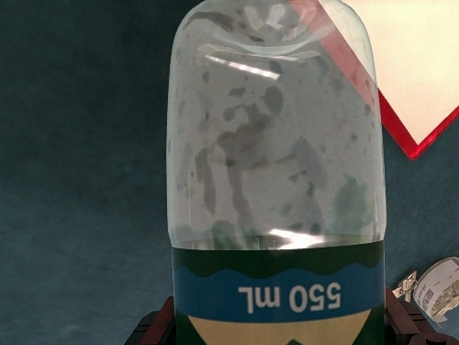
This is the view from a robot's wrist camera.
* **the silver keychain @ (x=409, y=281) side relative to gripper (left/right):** right
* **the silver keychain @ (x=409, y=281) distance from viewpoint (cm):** 40.2
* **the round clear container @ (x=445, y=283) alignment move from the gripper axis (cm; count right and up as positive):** 14.7, -7.3
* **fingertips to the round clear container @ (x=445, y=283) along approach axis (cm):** 23.0
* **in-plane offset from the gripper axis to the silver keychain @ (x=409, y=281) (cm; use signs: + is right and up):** 11.7, -7.2
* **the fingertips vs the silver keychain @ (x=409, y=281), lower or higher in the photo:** lower
